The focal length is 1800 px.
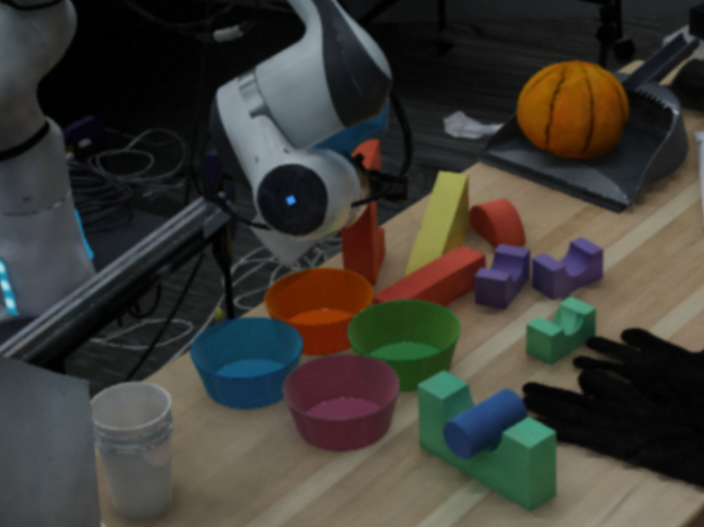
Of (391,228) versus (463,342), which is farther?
(391,228)

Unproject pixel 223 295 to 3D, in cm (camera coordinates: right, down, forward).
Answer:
(-27.9, 7.1, 391.7)

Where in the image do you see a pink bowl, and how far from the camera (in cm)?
[364,396], 187.1 cm

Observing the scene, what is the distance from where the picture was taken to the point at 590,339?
1.93 metres

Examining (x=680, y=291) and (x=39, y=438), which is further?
(x=680, y=291)

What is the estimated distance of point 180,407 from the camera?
1.88 meters

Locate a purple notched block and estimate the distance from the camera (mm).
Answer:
(547, 282), 2018 mm

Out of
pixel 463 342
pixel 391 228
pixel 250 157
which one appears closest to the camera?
pixel 250 157

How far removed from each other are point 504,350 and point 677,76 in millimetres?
647

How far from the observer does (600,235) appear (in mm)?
2143

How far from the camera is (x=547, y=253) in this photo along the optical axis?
2.11 meters

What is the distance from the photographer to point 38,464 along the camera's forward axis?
1421mm

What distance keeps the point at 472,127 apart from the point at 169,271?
445mm

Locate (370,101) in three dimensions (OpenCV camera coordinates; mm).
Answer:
(17, -155, 1719)

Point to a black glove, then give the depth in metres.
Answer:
[685, 393], 1.830 metres

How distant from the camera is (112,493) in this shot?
1.72 metres

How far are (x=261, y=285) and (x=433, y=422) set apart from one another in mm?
2217

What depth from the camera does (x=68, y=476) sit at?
4.696 ft

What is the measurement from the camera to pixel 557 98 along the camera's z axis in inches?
88.33

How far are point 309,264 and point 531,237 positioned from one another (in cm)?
186.7
